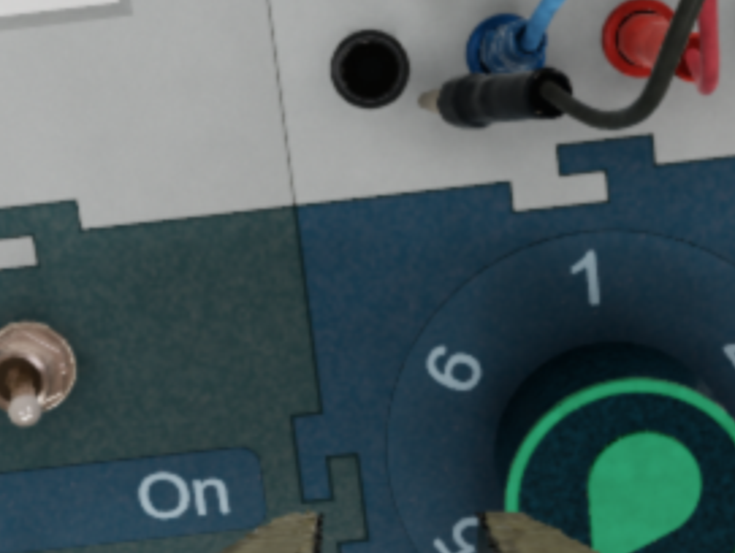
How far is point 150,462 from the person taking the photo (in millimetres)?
222

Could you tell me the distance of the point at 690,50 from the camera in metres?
0.172

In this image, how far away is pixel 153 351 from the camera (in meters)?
0.218

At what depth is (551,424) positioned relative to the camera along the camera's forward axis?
0.648 feet

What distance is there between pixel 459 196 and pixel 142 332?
6.1cm

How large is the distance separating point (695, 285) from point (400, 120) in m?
0.059

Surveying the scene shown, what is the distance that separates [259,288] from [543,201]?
0.052 metres

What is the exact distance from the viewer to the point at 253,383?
21.9 cm

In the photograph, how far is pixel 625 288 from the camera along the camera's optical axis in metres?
0.214

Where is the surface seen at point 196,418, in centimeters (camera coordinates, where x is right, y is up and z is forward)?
(-3.1, -2.5, 22.1)

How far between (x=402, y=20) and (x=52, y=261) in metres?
0.074

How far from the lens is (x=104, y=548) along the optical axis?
22.7 cm

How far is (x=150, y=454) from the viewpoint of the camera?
0.730ft

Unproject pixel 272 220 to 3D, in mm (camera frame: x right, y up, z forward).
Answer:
(-17, 10, 211)
